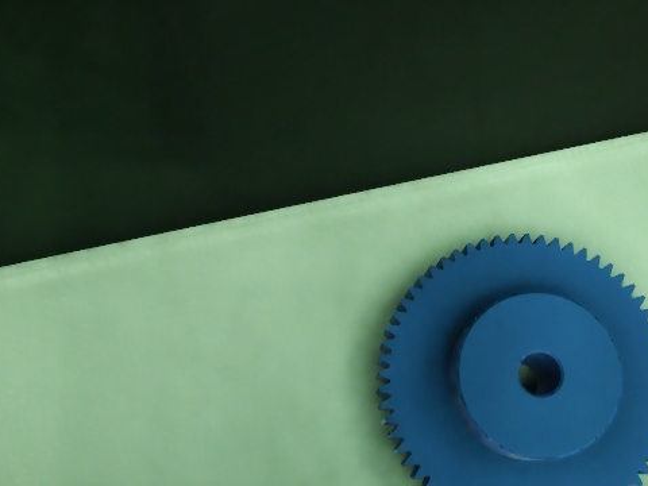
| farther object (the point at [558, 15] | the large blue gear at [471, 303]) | the point at [558, 15] |
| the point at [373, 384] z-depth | 209 mm |
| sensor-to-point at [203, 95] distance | 230 mm |
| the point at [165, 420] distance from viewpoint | 206 mm |
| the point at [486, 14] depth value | 236 mm |
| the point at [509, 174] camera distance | 220 mm |
